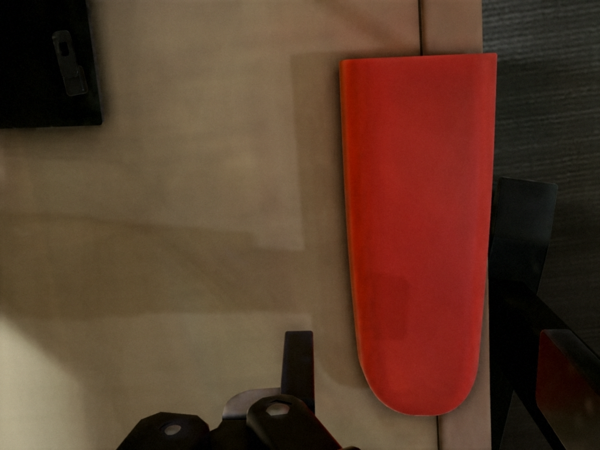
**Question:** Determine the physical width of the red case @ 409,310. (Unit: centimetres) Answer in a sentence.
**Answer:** A gripper closing on the red case @ 409,310 needs an opening of about 4.3 cm.

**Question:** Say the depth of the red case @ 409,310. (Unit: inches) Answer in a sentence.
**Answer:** The distance between the lens and the red case @ 409,310 is 7.6 in.

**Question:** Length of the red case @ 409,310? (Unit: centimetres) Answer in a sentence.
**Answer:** Based on the photo, the length of the red case @ 409,310 is estimated at 11.3 cm.

